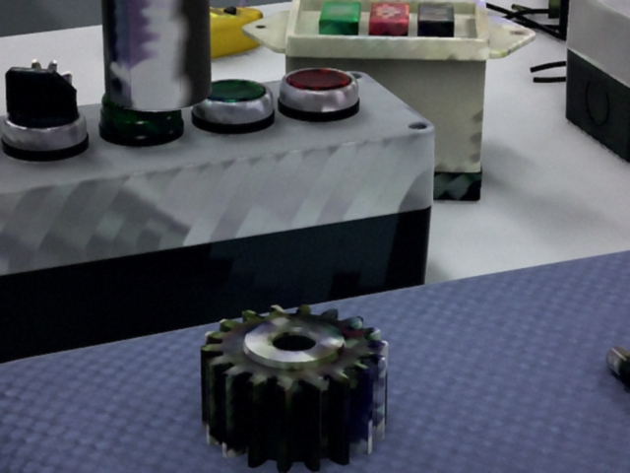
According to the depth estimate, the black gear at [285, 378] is 48 cm from the camera.
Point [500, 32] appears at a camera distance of 76 cm.
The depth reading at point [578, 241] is 74 cm.
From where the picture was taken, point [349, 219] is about 67 cm away.
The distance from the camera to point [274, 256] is 66 cm.
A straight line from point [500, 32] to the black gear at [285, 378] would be 31 cm long.
